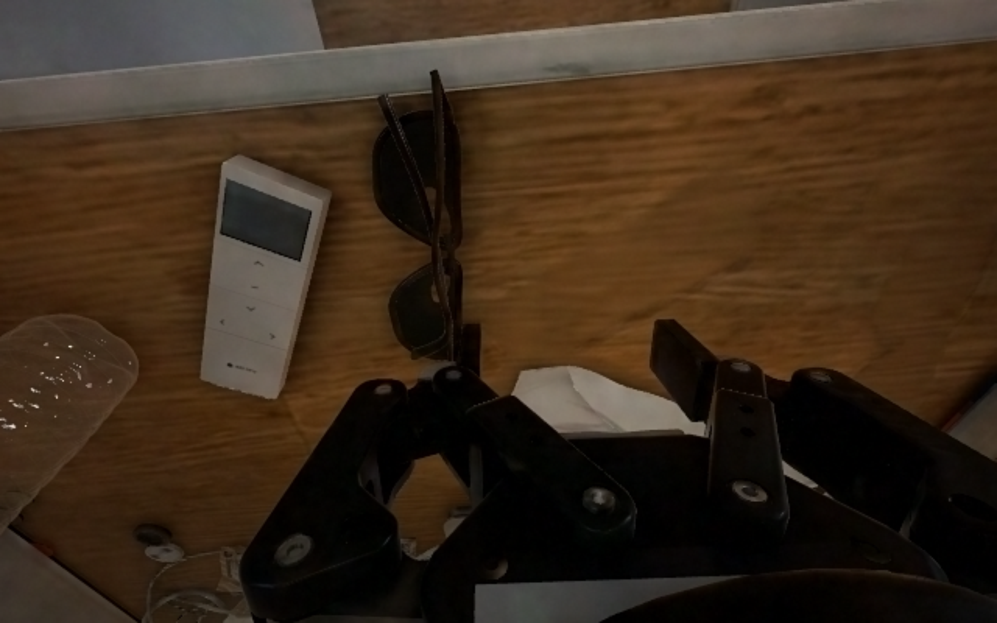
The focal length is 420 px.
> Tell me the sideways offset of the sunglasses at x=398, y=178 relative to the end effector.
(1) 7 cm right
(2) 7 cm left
(2) 7 cm left
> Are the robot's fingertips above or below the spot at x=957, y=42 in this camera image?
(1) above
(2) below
(2) below
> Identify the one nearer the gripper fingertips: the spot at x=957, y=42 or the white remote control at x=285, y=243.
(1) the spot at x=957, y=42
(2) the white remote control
(2) the white remote control
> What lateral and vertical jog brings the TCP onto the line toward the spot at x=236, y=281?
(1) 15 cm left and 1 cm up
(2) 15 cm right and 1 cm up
(1) 15 cm left and 1 cm up
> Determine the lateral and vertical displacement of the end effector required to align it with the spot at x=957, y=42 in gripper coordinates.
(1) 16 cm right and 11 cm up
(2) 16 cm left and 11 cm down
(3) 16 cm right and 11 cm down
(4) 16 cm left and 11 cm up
(1) 16 cm right and 11 cm up
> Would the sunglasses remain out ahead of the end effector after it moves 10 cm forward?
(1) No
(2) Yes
(1) No
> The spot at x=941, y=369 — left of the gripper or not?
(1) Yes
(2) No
(2) No
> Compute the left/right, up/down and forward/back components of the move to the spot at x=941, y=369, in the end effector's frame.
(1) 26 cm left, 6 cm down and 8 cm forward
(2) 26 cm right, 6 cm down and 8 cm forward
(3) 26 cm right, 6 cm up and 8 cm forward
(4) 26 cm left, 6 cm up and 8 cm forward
(2) 26 cm right, 6 cm down and 8 cm forward
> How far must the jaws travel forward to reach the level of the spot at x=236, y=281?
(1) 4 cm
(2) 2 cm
(1) 4 cm
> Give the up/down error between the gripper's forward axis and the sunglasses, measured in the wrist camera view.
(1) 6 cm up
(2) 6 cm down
(1) 6 cm up
